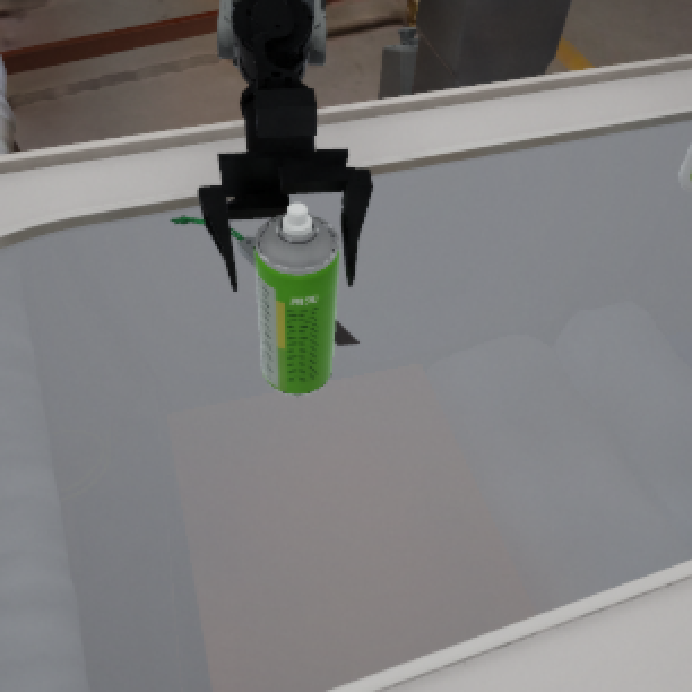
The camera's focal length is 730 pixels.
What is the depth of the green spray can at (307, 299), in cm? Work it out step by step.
True size ~ 6.1 cm
Edge pixels: (258, 299), (336, 299)
Size in pixels = 336 - 258 = 78 px
Distance from the camera = focal length * true size / size in pixels = 730 * 6.1 / 78 = 57.1 cm
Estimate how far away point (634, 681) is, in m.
0.512
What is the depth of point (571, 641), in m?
0.527
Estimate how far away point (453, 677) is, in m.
0.507
